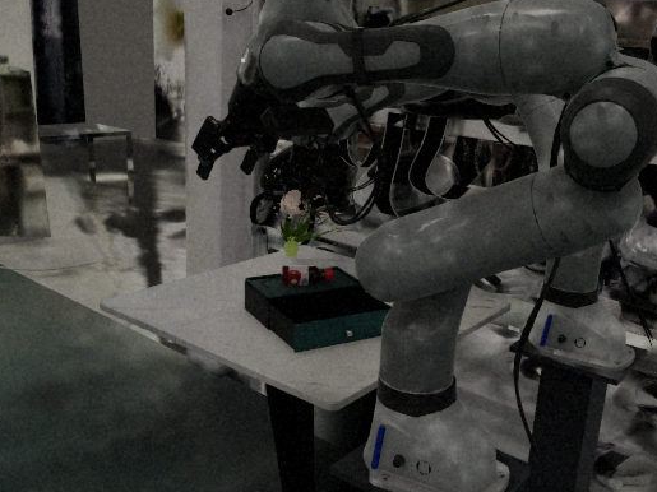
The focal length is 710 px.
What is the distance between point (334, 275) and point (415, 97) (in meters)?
0.458

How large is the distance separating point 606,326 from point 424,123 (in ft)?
3.234

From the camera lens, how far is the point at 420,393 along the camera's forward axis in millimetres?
995

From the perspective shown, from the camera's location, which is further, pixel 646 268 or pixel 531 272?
pixel 531 272

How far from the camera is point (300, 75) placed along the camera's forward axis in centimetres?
86.7

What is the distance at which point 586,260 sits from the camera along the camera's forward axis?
1.421m

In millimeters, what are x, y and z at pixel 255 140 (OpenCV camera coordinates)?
(-111, -162, 1109)

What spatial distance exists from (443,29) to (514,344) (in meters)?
0.892

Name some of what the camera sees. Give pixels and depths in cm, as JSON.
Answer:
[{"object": "dark green drawer", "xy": [290, 326], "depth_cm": 145.9}, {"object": "pink artificial flowers", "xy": [290, 250], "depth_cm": 193.4}]

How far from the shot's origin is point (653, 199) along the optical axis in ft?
7.618

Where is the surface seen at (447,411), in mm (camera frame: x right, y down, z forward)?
(170, 237, 1008)

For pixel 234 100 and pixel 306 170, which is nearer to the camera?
pixel 234 100

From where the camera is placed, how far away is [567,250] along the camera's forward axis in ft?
2.747

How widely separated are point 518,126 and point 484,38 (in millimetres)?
1248

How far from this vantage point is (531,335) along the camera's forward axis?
5.020 feet

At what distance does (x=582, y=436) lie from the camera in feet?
4.849

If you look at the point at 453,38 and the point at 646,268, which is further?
the point at 646,268

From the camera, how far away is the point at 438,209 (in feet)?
2.991
